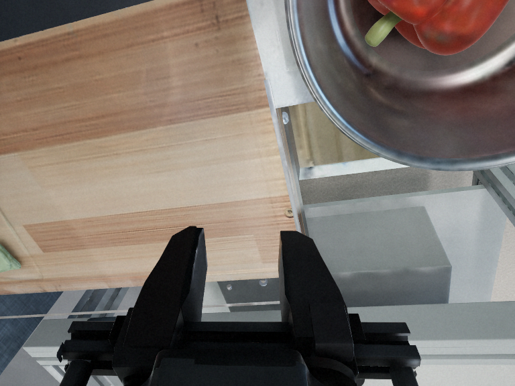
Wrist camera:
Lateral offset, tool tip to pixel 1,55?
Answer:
0.139 m to the left
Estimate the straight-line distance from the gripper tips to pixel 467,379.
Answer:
About 0.408 m
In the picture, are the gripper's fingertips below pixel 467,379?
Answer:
No
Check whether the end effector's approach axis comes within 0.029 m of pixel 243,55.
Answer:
No
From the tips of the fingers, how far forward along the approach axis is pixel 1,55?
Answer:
About 0.104 m
